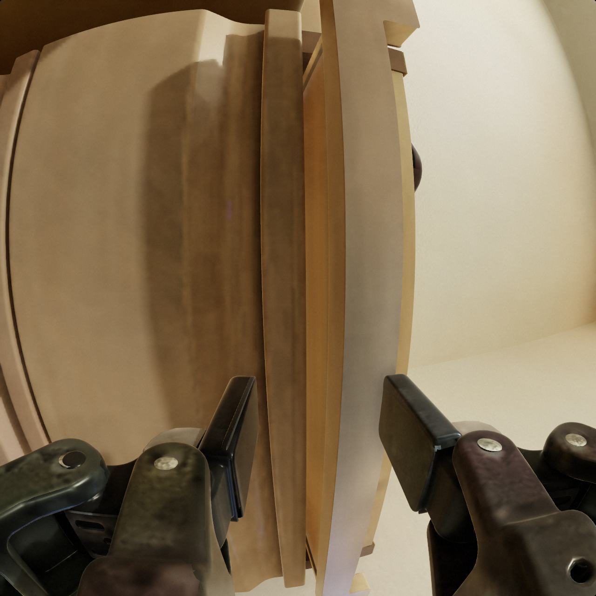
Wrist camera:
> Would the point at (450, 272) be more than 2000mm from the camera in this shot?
No
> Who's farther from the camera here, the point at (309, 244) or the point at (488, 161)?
The point at (488, 161)
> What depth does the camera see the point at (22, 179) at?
Around 82mm
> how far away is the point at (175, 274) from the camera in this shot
Around 105mm
